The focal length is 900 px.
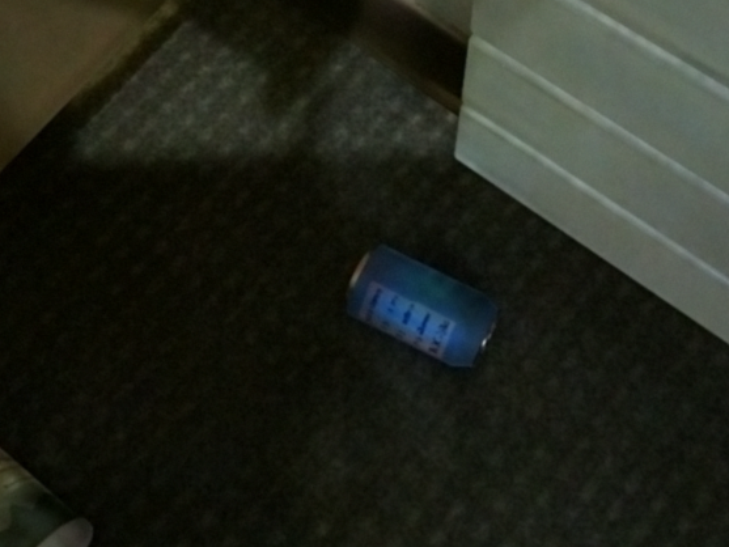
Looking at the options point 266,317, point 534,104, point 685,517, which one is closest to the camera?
point 534,104

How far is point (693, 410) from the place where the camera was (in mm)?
753

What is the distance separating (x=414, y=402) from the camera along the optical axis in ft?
2.49

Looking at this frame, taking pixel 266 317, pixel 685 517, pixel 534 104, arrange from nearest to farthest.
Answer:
pixel 534 104 → pixel 685 517 → pixel 266 317

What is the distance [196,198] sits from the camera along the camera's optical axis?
0.83m

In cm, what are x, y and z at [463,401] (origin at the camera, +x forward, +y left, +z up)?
(75.9, -8.4, -10.8)

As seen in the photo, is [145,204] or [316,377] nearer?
[316,377]

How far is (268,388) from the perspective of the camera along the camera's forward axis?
0.77 meters

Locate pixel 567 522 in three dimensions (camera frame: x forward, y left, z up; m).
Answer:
(0.723, -0.164, -0.201)

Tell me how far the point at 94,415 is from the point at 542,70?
48.0 centimetres

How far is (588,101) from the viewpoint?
49.3cm

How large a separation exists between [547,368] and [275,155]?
1.045 feet

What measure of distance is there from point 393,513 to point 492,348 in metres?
0.16

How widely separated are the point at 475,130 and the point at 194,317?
0.32 meters

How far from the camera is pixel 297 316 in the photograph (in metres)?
0.79

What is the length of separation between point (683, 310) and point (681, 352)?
0.600 feet

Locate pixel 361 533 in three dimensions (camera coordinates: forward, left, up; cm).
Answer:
(72.3, 0.2, -20.9)

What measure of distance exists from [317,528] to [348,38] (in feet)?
1.54

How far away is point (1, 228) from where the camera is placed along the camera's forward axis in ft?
2.70

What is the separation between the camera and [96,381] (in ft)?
2.53

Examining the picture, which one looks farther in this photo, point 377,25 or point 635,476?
point 377,25

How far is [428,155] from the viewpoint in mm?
842

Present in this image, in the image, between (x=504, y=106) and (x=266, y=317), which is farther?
(x=266, y=317)
